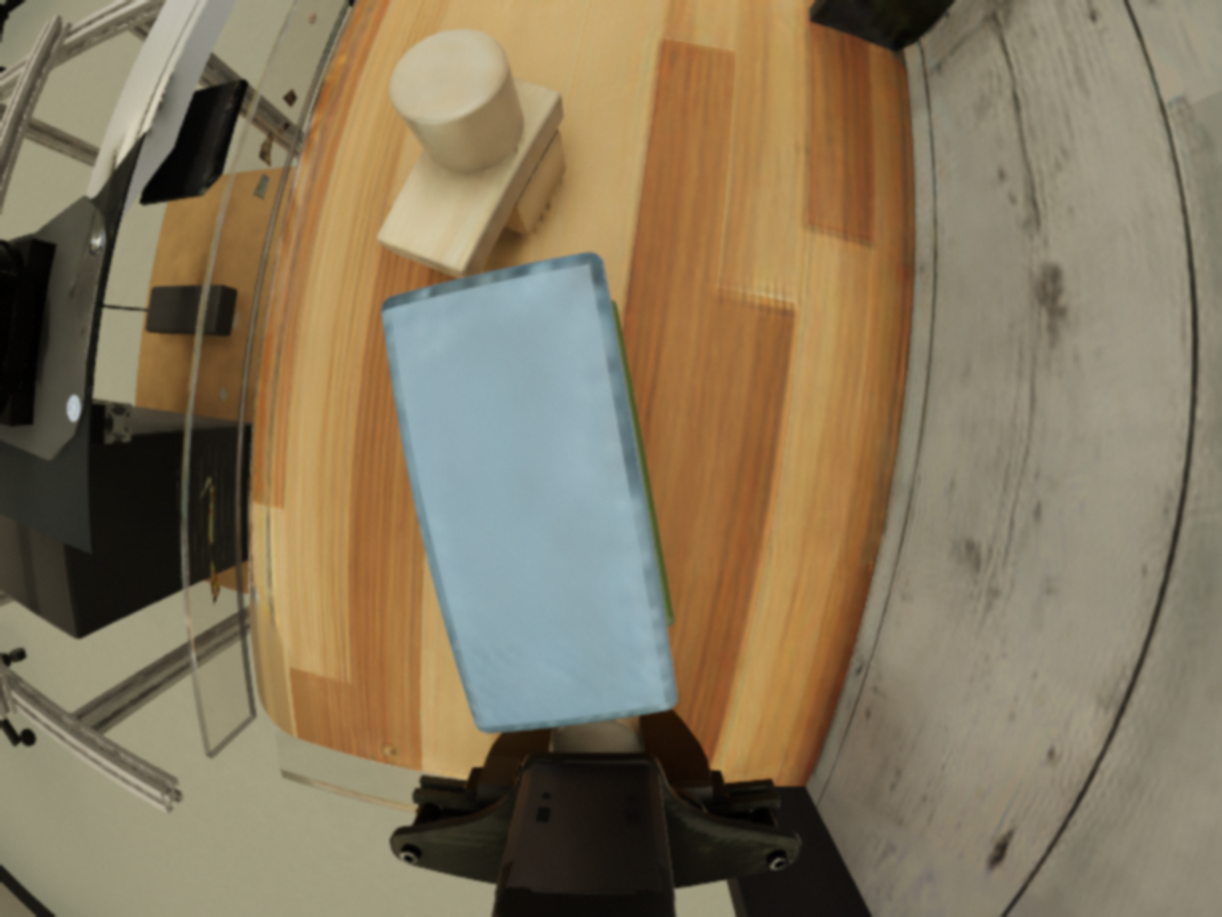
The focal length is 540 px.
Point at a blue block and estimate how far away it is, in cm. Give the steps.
Location: (544, 430)
Endpoints: (417, 518), (642, 478)
Size in the image = √((642 - 417)² + (518 - 478)²) = 229 px
Actual size ≈ 2.8 cm
Distance from the camera = focal length × actual size / size in the image = 540 × 2.8 / 229 = 6.6 cm
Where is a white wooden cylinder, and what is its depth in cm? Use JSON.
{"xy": [457, 109], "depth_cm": 9.6}
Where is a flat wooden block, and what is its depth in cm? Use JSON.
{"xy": [435, 226], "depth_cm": 12.8}
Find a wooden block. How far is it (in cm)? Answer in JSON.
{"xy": [549, 167], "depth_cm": 15.1}
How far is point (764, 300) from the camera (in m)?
0.175
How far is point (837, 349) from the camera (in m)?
0.177
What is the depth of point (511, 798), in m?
0.100
